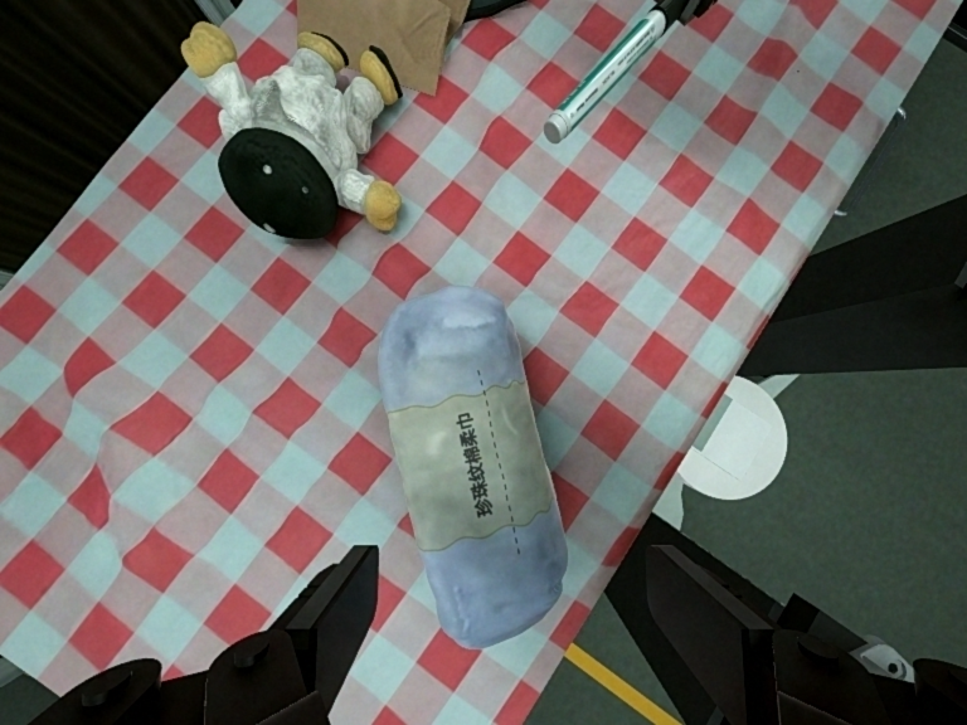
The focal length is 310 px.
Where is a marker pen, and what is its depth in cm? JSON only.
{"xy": [578, 98], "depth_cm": 18.7}
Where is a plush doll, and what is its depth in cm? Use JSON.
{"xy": [310, 168], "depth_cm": 24.1}
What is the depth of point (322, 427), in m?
0.282
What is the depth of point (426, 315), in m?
0.186
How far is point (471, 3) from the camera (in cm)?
31.6
